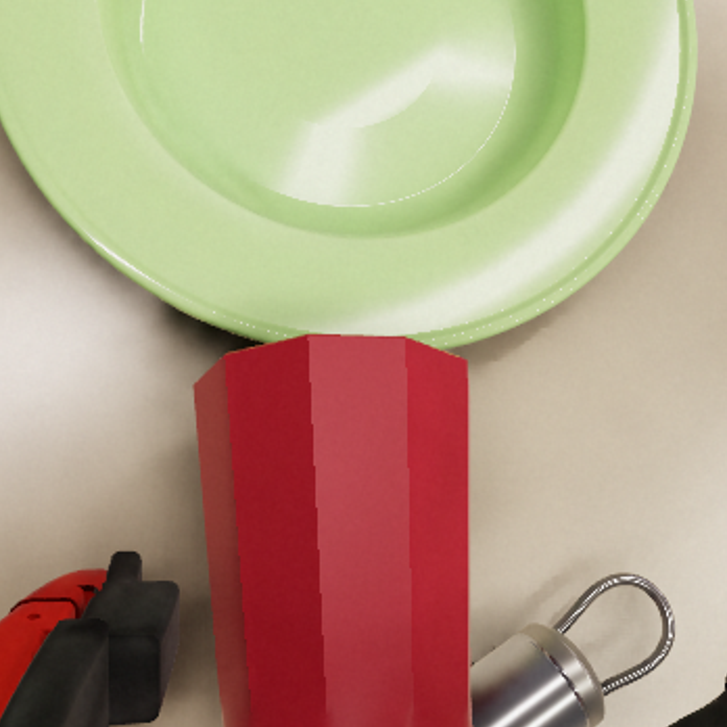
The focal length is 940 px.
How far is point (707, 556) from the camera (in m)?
0.166
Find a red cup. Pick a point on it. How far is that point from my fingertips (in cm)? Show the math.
Where the fingertips would meet: pixel (294, 583), depth ≈ 12.8 cm
Red cup: pixel (383, 464), depth ≈ 11.9 cm
Forward = object depth - fingertip depth = 11.9 - 12.8 = -0.9 cm
Right of the fingertips ≈ 1.1 cm
Down from the fingertips ≈ -1.8 cm
Distance = √(forward² + right² + down²) = √((-0.9)² + 1.1² + (-1.8)²) = 2.3 cm
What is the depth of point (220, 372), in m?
0.130
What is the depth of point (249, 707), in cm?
11.3
